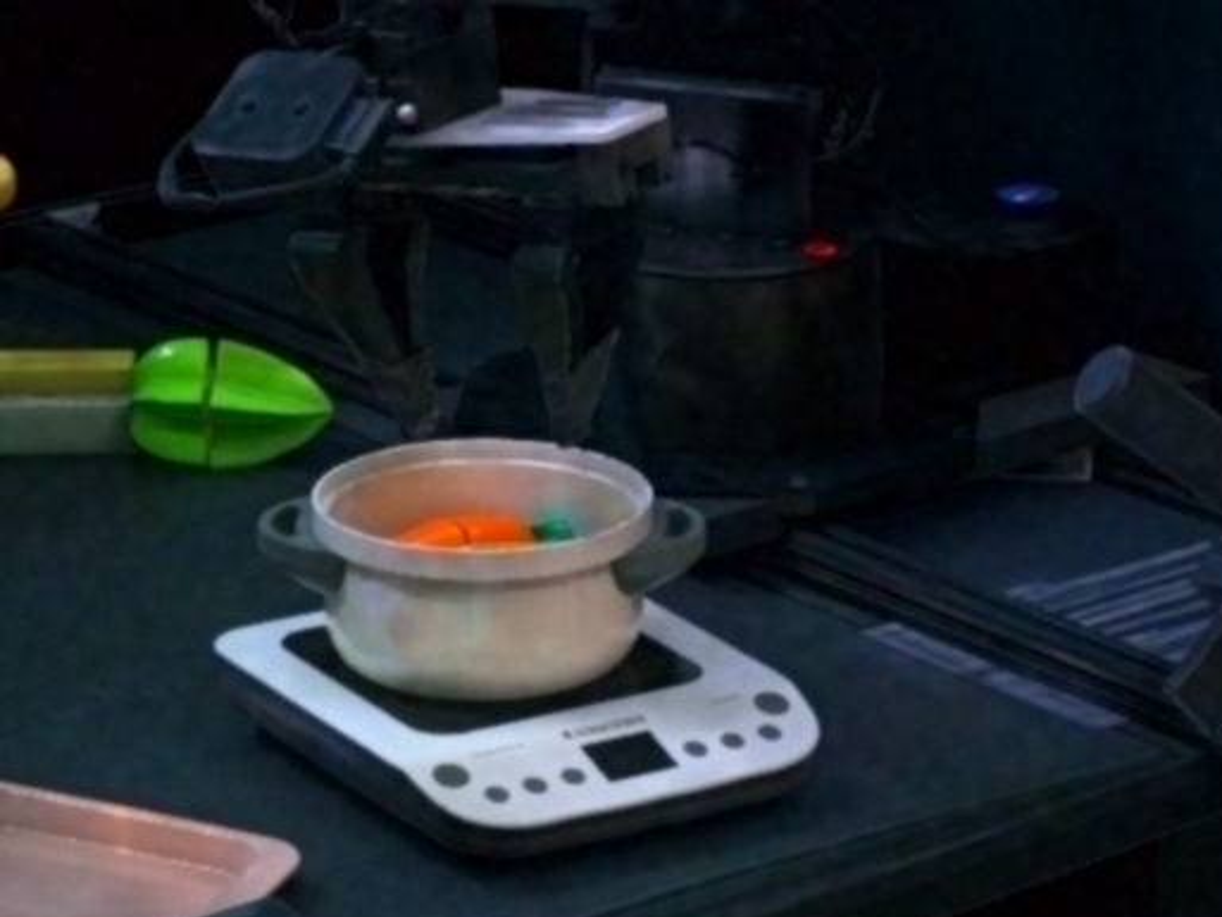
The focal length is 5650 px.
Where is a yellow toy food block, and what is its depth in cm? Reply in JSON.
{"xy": [72, 372], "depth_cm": 224.1}
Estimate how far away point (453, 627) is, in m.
1.90
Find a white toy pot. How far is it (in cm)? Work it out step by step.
Pixel: (546, 618)
Endpoints: (279, 569), (688, 569)
Size in the image = 688 - 279 = 409 px
Real size ≈ 13.8 cm
Depth = focal length × real size / size in the image = 5650 × 13.8 / 409 = 190.6 cm
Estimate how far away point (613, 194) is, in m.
1.84
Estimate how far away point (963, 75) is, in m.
2.38
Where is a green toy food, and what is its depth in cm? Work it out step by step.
Pixel: (277, 420)
Endpoints: (271, 355), (271, 456)
Size in the image = 456 - 355 = 101 px
Real size ≈ 4.0 cm
Depth = focal length × real size / size in the image = 5650 × 4.0 / 101 = 223.8 cm
